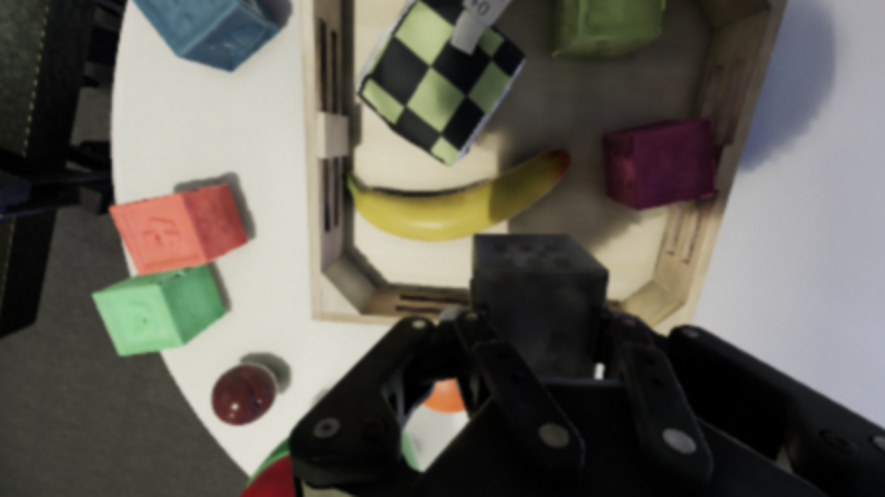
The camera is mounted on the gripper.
Question: After going 0.15 m forward, am I still short of the yellow banana at (455, 223)? Yes or no?
Answer: No

Question: Break down the path from the hand to the dark red plum at (248, 393) into its three gripper-frame parts. Roughly is fine.
Answer: Left 0.22 m, down 0.14 m and forward 0.09 m

Question: Along the gripper's pointing direction, would the dark pink block at (677, 167) lie beyond a 0.16 m advance? Yes or no?
Answer: No

Question: To aim straight at the yellow-green block at (603, 4), how far up or down in the tool frame should the gripper travel? Roughly is fine.
Answer: Up 0.16 m

